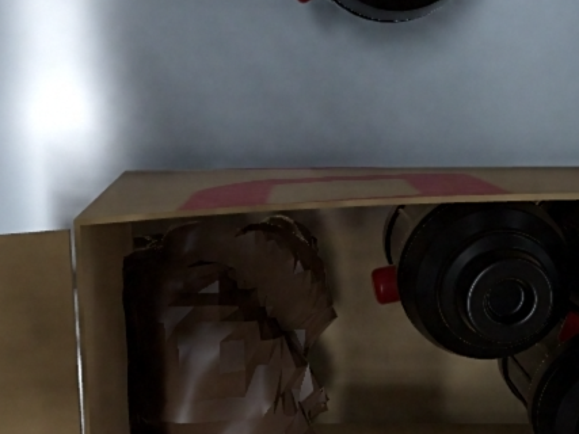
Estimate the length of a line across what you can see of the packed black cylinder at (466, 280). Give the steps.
True size ≈ 4.6 cm
Edges: (371, 280), (573, 280)
Apparent size = 573 − 371 = 202 px
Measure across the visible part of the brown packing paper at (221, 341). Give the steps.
True size ≈ 5.3 cm
Edges: (127, 346), (319, 336)
Apparent size = √((319 − 127)² + (346 − 336)²) = 192 px
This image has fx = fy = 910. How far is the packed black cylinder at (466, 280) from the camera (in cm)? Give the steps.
Distance from the camera = focal length × true size ÷ apparent size = 910 × 4.6 ÷ 202 = 20.7 cm
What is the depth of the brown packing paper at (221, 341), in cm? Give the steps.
Distance from the camera = focal length × true size ÷ apparent size = 910 × 5.3 ÷ 192 = 25.1 cm
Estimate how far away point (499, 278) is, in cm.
19.2
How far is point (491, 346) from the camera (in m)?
0.204
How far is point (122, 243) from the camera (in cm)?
23.8
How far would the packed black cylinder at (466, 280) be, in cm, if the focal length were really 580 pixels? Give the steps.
Distance from the camera = focal length × true size ÷ apparent size = 580 × 4.6 ÷ 202 = 13.2 cm
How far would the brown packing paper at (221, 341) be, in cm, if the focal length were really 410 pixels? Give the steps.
Distance from the camera = focal length × true size ÷ apparent size = 410 × 5.3 ÷ 192 = 11.3 cm
